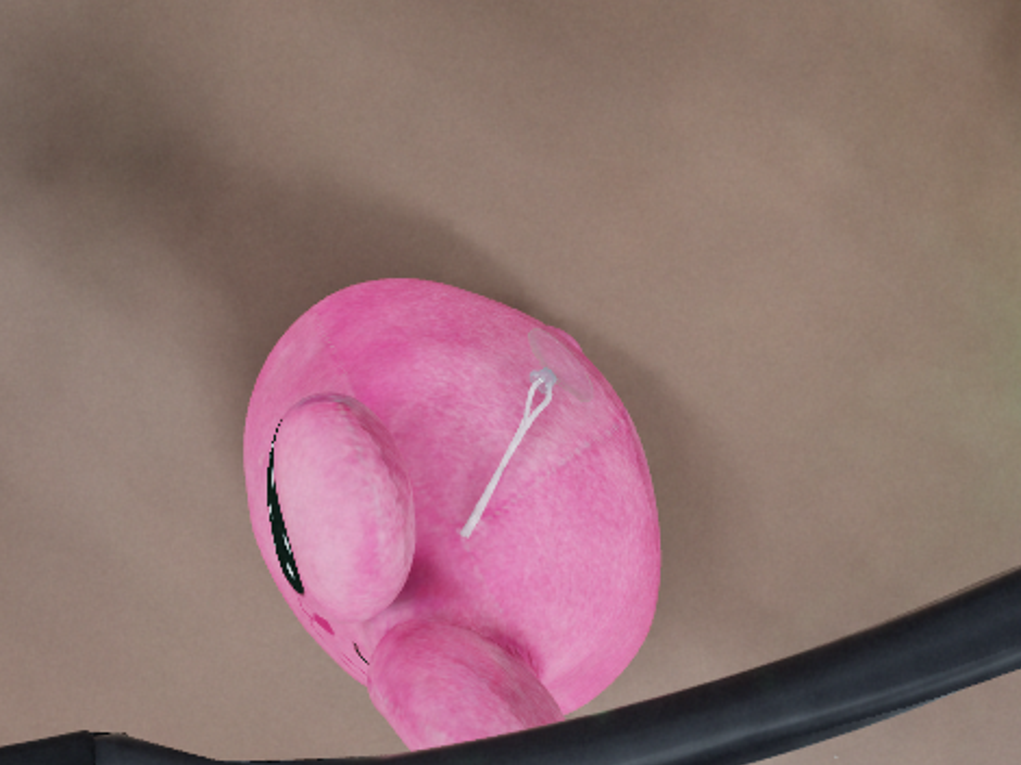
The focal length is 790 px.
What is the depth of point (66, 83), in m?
0.369
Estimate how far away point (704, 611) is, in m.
0.373
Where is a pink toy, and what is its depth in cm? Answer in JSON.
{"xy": [496, 527], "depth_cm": 22.3}
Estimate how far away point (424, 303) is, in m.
0.285
